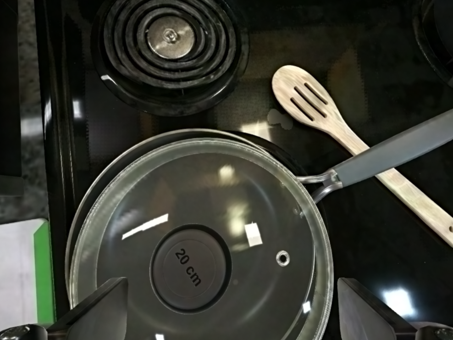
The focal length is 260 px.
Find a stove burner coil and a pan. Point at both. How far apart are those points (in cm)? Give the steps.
Stove burner coil: pixel (168, 42), depth ≈ 30.2 cm
Pan: pixel (351, 170), depth ≈ 23.4 cm
Gap across the image ≈ 22.8 cm
Depth gap = 30.2 − 23.4 = 6.8 cm
Distance = √(gap across the image² + depth gap²) = √(22.8² + 6.8²) = 23.8 cm
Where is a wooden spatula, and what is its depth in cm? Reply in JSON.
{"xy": [332, 125], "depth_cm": 31.3}
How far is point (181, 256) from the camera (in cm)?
16.1
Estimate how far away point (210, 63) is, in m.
0.305
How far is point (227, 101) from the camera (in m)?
0.313
